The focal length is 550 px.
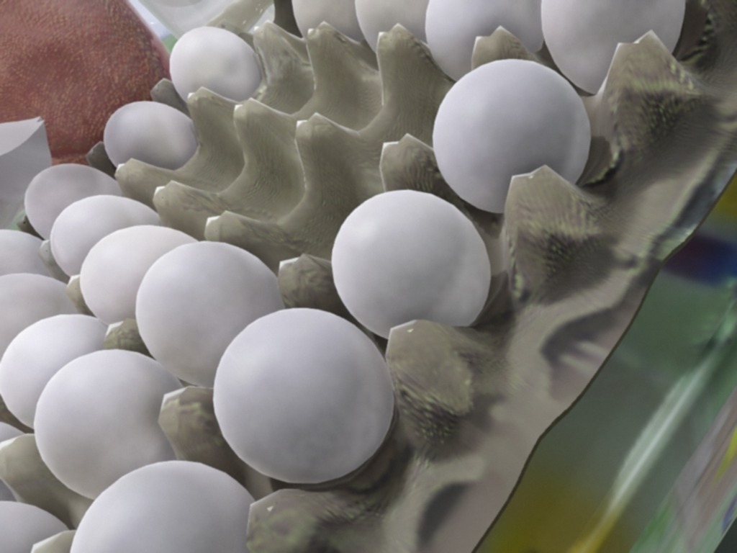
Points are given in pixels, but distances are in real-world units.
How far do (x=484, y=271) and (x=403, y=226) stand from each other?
1.05 inches

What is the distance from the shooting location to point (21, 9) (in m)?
0.269

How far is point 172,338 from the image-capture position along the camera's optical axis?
0.498ft

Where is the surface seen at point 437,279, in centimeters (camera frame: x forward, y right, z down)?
(12.8, 1.6, 0.1)

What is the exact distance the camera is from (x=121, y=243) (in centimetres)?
18.9

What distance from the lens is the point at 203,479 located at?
0.422 feet

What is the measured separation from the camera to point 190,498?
0.122 m

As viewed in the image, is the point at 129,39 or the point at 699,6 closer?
the point at 699,6

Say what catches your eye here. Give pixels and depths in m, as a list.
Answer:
- egg (278, 377): 0.120 m

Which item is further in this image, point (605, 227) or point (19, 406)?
point (19, 406)

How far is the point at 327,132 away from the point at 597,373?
0.123 meters

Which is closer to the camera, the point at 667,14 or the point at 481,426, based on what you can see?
the point at 481,426

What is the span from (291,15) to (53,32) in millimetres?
127

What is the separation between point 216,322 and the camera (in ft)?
0.497

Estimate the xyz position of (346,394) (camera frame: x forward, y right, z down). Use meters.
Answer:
(0.123, -0.005, 0.027)

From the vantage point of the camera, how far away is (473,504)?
11.9 centimetres

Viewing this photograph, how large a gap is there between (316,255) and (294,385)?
0.094 m

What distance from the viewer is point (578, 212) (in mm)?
135
